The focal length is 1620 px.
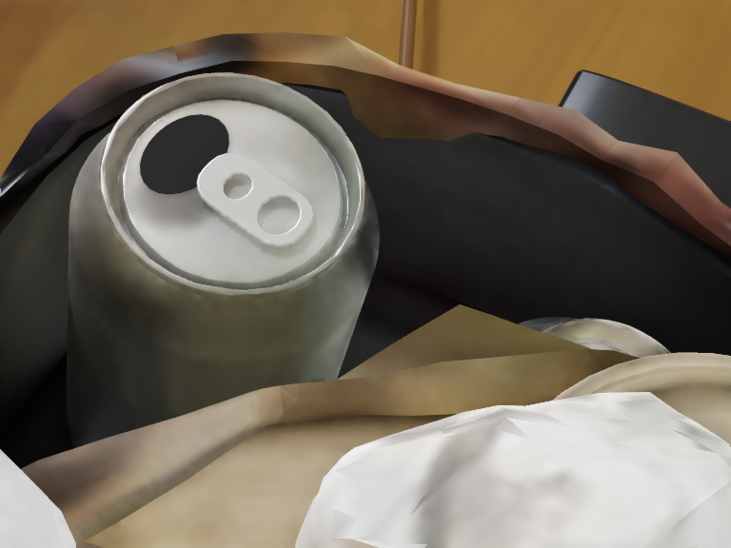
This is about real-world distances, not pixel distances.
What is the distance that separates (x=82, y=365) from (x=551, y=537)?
0.640 ft

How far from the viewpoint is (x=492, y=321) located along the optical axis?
1.013 ft

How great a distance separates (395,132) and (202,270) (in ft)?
0.24

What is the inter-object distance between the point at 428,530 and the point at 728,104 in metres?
0.85

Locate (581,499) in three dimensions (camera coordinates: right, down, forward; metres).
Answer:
(0.026, 0.028, 0.198)

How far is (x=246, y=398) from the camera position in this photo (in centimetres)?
27.3

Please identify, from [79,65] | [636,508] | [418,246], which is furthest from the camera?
[79,65]

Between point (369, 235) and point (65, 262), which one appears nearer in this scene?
point (369, 235)

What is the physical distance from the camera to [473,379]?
0.935 feet

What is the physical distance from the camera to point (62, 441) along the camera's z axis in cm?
41.7

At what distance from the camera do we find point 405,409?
0.966 ft

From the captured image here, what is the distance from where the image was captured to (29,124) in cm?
96.9

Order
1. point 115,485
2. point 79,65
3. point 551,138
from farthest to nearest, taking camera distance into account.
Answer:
point 79,65 → point 551,138 → point 115,485

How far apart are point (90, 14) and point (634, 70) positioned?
1.118 feet

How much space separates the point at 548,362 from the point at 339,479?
83 millimetres

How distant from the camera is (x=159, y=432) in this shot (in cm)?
26.3

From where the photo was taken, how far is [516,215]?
15.59 inches

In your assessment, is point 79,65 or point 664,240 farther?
point 79,65

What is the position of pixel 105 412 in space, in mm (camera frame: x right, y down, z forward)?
(-60, 32, 374)

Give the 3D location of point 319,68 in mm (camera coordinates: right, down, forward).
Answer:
(-11, -47, 369)

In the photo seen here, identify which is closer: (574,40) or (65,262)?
(65,262)

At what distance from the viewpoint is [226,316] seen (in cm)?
32.5
